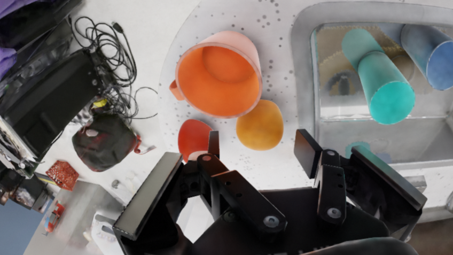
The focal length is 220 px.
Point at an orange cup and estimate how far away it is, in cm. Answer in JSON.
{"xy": [222, 56], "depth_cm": 16.6}
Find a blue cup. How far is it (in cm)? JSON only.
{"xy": [428, 47], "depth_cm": 11.1}
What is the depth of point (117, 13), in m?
0.740
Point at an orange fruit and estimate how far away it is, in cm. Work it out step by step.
Position in the image: (254, 132)
Endpoints: (242, 143), (280, 112)
Apparent span = sqrt((280 - 242)^2 + (143 - 112)^2) = 49 px
Real span: about 4.1 cm
Depth = focal length * real span / apparent span = 220 * 4.1 / 49 = 18.4 cm
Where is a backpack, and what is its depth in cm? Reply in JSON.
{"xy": [113, 133], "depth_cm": 105.1}
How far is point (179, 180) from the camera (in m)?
0.109
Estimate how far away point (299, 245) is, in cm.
6.7
